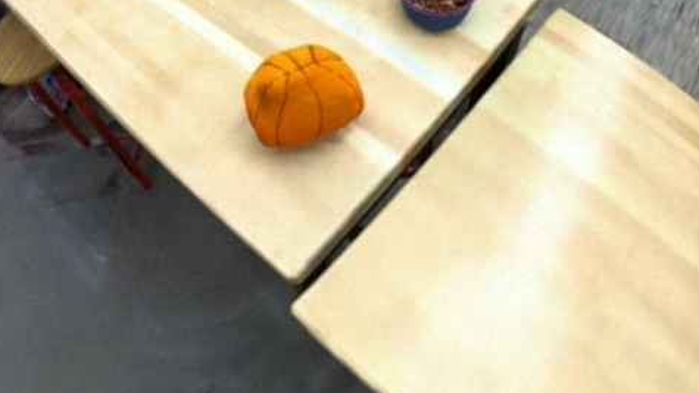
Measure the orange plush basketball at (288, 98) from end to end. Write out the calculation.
Actual size ≈ 13.8 cm
Opposite edges: (245, 114), (355, 74)
Size in pixels = √((355 − 245)² + (114 − 74)²) = 117 px
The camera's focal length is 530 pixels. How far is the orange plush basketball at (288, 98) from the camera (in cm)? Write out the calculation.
Depth = focal length × actual size ÷ size in pixels = 530 × 13.8 ÷ 117 = 62.5 cm
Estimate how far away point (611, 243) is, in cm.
55.2
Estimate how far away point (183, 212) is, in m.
1.722
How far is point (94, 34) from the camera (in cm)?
82.0
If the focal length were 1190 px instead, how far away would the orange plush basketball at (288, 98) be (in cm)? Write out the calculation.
Depth = focal length × actual size ÷ size in pixels = 1190 × 13.8 ÷ 117 = 140.4 cm
